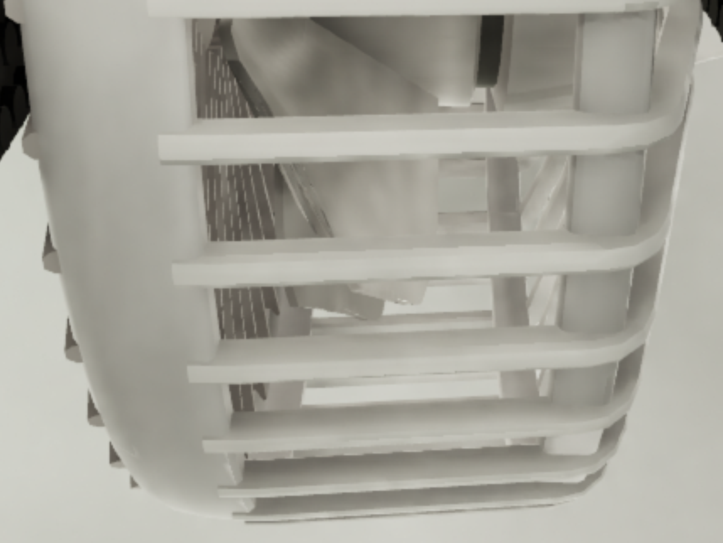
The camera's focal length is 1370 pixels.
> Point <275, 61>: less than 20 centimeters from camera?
Yes.
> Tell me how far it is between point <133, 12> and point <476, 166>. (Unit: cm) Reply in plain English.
About 12.0 centimeters.
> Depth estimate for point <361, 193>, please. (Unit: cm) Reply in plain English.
Point <361, 193> sits about 11.5 centimeters away.
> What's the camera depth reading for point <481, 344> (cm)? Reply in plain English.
9.6 centimeters.
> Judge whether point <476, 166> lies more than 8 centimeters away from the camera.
Yes.
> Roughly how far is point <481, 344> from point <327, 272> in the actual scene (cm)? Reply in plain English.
roughly 1.3 centimeters
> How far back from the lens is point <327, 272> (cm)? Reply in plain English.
9.0 centimeters from the camera.
